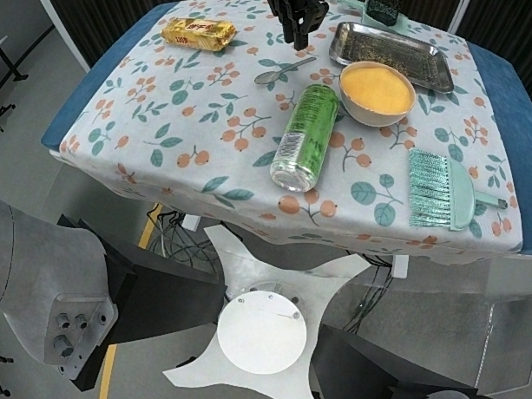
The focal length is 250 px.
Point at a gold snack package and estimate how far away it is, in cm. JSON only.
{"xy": [193, 32], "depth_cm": 42.0}
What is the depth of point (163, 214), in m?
1.039
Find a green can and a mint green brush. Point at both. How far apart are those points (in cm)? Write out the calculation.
Green can: pixel (304, 127), depth ≈ 28.7 cm
Mint green brush: pixel (456, 197), depth ≈ 29.7 cm
Difference in the image plane ≈ 23.4 cm
Depth difference = 29.7 - 28.7 = 1.0 cm
Straight-line distance = √(difference in the image plane² + depth difference²) = √(23.4² + 1.0²) = 23.4 cm
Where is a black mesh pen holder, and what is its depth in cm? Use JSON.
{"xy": [389, 22], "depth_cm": 51.4}
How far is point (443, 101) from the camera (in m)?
0.392
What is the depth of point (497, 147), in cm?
34.8
